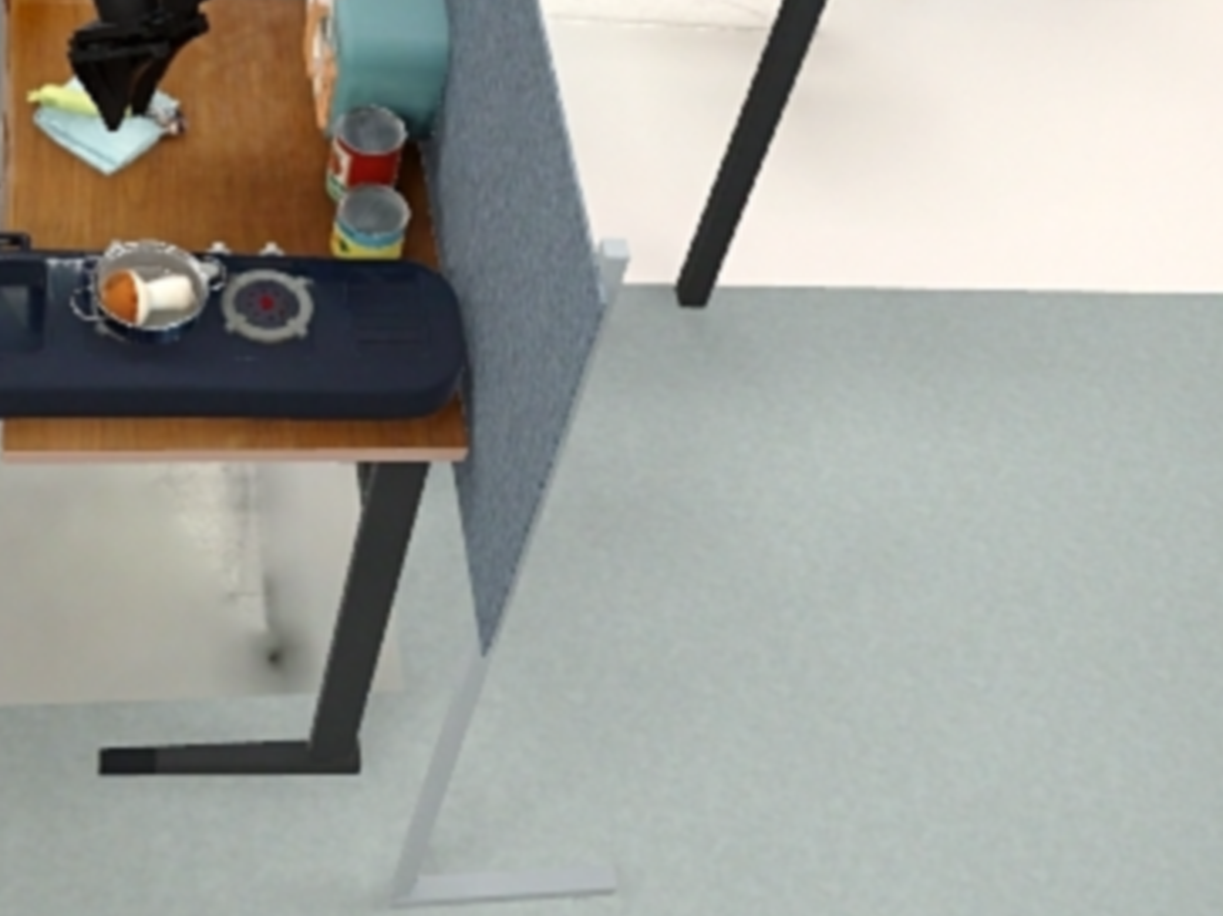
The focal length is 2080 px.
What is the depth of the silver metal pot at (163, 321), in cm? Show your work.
Actual span ≈ 10.3 cm
Edge pixels: (104, 254), (195, 324)
Apparent span = √((195 − 104)² + (324 − 254)²) = 115 px
Distance = focal length × actual span / apparent span = 2080 × 10.3 / 115 = 186.3 cm
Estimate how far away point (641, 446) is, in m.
2.788
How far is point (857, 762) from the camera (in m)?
2.545
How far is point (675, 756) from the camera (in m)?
2.496
